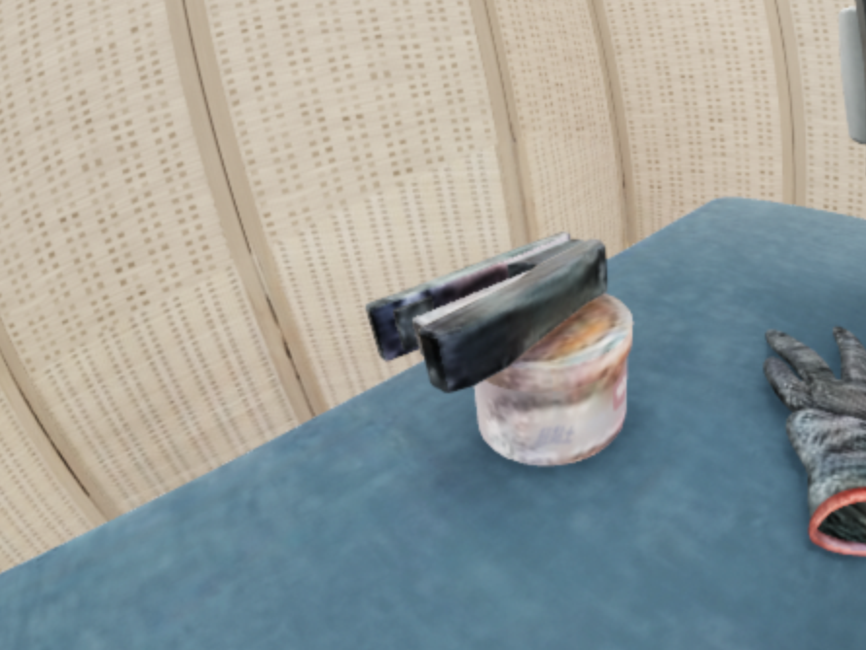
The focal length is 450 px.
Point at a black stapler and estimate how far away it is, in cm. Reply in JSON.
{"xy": [448, 324], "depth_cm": 17.2}
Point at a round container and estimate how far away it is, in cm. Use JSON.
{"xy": [514, 423], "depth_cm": 20.5}
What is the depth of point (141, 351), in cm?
63.1
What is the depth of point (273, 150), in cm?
63.9
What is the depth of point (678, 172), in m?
0.988
